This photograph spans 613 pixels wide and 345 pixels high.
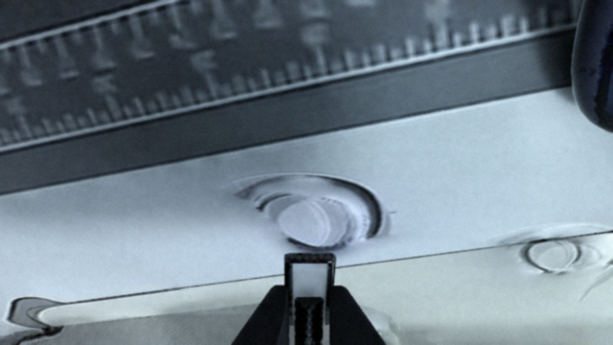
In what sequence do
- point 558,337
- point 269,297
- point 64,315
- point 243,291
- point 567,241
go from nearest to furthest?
point 269,297 < point 567,241 < point 243,291 < point 64,315 < point 558,337

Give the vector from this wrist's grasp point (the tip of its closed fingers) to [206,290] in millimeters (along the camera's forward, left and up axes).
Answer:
(98, 40, -18)

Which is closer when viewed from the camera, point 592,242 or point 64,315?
point 592,242

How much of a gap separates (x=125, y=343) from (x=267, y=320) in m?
0.166

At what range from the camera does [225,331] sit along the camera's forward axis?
223 mm

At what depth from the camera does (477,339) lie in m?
0.274

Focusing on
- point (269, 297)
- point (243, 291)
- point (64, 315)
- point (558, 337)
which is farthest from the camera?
point (558, 337)

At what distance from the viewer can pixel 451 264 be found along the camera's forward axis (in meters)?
0.192

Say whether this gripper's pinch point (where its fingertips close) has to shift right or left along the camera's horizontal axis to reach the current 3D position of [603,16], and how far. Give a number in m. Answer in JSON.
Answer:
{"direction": "right", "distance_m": 0.046}

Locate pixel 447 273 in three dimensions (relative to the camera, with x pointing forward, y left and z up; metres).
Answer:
(0.200, -0.052, -0.037)

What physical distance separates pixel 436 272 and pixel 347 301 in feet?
0.354

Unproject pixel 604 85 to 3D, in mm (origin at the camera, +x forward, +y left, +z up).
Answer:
(96, -53, 15)

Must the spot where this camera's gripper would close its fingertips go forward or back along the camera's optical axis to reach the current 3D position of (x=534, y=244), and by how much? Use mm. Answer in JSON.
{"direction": "forward", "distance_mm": 66}

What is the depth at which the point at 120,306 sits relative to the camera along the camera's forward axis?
0.225 m

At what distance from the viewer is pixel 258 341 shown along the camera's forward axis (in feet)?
0.270

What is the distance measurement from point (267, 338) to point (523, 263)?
13.7cm

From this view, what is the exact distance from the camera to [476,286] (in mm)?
211

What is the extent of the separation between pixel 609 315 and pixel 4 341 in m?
0.281

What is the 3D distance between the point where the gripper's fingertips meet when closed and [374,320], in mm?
125

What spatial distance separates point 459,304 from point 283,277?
8.0cm

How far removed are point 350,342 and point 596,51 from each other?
63 millimetres

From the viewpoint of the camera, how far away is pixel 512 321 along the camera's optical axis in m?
0.249

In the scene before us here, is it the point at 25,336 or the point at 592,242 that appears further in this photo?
the point at 25,336

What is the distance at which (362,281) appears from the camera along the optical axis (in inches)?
8.07

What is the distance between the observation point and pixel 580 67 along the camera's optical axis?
95 mm

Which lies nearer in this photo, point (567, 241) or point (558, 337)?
point (567, 241)

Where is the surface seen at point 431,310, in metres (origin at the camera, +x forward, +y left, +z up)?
(0.234, -0.054, -0.060)
